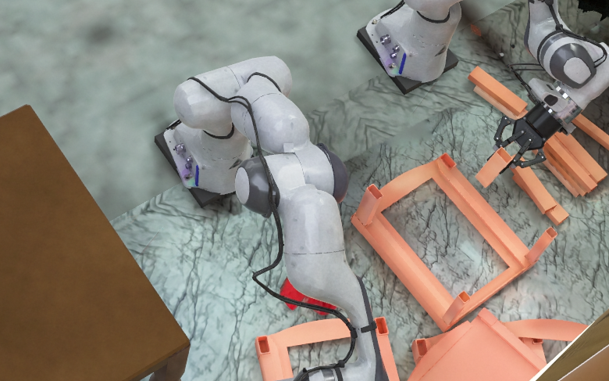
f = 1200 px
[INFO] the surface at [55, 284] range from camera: 221 centimeters
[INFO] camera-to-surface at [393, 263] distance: 274 centimeters
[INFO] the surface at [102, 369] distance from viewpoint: 215 centimeters
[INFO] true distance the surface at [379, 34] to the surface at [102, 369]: 124 centimeters
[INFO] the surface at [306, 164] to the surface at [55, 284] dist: 51 centimeters
